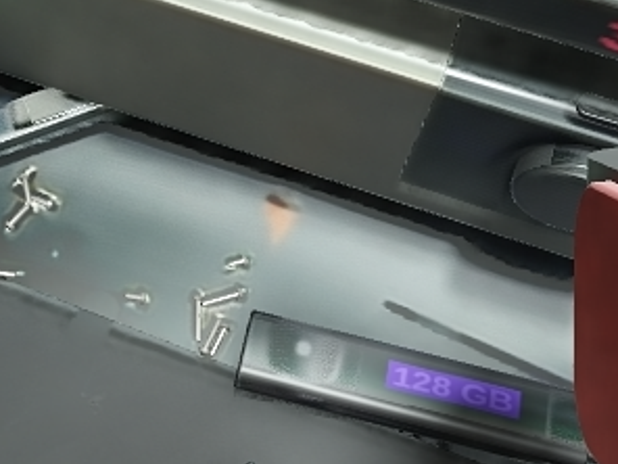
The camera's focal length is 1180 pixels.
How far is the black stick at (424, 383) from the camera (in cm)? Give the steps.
Real size ≈ 2.0 cm
Edges: (412, 434), (432, 355)
Size in pixels = √((432 − 412)² + (434 − 355)²) = 81 px
Distance from the camera = focal length × real size ÷ size in pixels = 1180 × 2.0 ÷ 81 = 29.1 cm
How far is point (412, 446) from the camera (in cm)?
28.6
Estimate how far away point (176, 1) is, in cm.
26.0
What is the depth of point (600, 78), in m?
0.249
